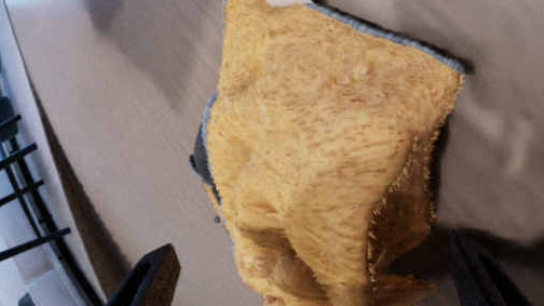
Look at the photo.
### is the point at (125, 21) left of the jaws
Yes

### gripper has to go right for the point at (433, 209)?
Yes

### How far apart sideways are the gripper tips and the orange cloth at (286, 103), and in what direction, in cm? Roughly is fine.
1 centimetre to the left

### How far is it, along the gripper's heading, from the fingertips to the orange cloth at (286, 103), in cm? Roughly is fine.
2 centimetres

### Looking down the gripper's axis, how far ahead of the tips is the point at (433, 209), in cm? Roughly is fine.
2 centimetres

